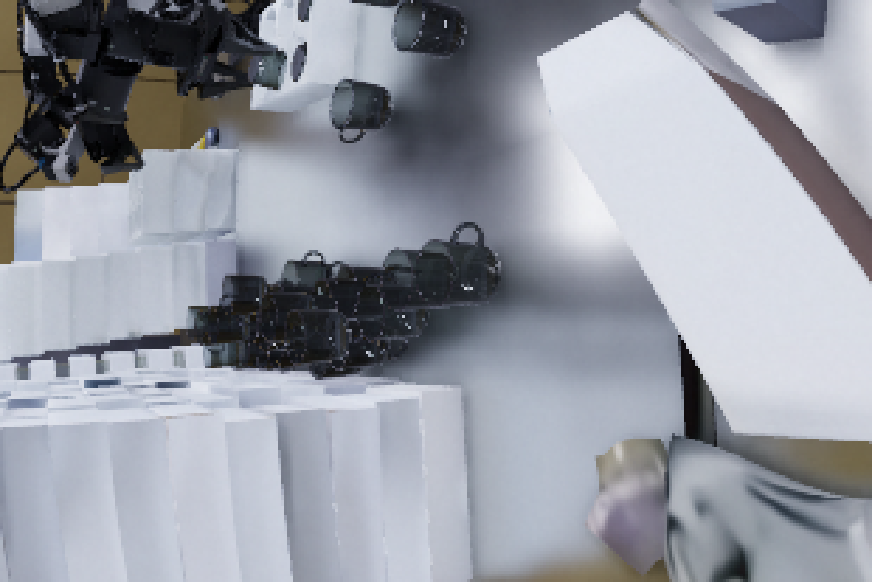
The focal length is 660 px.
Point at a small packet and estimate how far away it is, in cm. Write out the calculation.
Position in the image: (639, 487)
Endpoints: (624, 559), (629, 438)
Size in the image = sqrt((629 - 624)^2 + (559 - 438)^2) = 121 px
Actual size ≈ 8.0 cm
Distance = focal length * actual size / size in the image = 660 * 8.0 / 121 = 43.6 cm
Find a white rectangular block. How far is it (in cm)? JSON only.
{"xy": [296, 479], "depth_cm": 48.6}
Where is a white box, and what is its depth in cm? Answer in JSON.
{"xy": [797, 358], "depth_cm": 24.7}
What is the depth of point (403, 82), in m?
0.635
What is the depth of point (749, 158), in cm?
25.9
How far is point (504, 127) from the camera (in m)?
0.514
